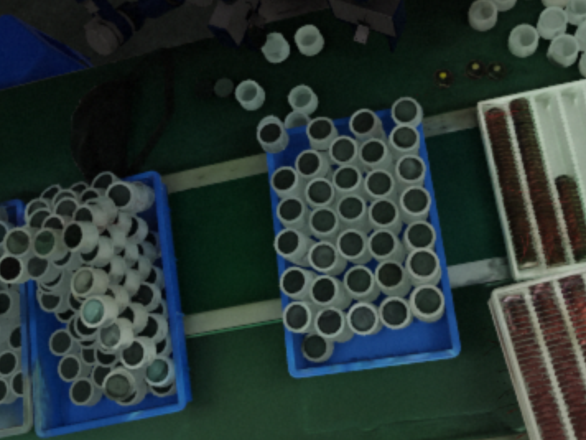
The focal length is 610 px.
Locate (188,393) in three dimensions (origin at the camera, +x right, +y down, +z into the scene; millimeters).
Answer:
(-232, 386, 1415)

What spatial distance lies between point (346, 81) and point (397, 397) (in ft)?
2.448

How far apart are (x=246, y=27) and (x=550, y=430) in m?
1.026

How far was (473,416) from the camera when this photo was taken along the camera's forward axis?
1.263 meters

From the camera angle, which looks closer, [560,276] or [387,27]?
[560,276]

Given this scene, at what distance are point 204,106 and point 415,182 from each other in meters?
0.615

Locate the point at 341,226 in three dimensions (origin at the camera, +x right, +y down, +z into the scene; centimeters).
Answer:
(10.7, 1.4, 133.5)

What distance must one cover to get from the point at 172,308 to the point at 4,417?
1.705 feet

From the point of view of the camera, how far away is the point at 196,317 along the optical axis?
4.821ft

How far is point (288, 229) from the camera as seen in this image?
4.318 feet

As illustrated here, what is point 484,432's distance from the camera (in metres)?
1.251

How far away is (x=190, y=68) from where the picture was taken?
161.7 cm

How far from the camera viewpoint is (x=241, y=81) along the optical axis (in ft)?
5.148

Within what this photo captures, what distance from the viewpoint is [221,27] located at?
1.304m

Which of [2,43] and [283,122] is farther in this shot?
[2,43]

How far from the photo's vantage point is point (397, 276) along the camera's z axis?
1.234 m

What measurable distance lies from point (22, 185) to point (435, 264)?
44.22 inches

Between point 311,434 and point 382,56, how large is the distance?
889 millimetres

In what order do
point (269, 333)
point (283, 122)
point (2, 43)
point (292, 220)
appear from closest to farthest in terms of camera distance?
point (292, 220), point (269, 333), point (283, 122), point (2, 43)

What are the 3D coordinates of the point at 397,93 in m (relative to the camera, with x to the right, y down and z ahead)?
(0.251, -0.305, 1.449)

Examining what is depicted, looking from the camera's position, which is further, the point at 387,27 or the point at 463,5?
the point at 463,5

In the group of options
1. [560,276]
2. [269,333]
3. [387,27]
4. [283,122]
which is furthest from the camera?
[283,122]

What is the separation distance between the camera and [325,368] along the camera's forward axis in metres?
1.288
